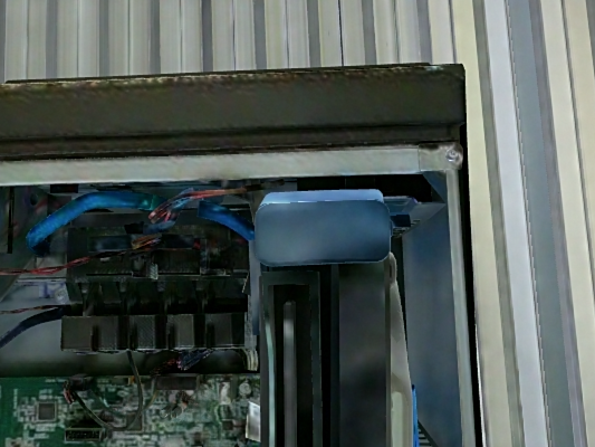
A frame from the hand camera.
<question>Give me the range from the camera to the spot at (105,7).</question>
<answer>429 mm</answer>
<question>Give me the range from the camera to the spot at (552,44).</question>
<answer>398 mm</answer>
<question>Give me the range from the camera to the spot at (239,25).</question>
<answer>410 mm</answer>
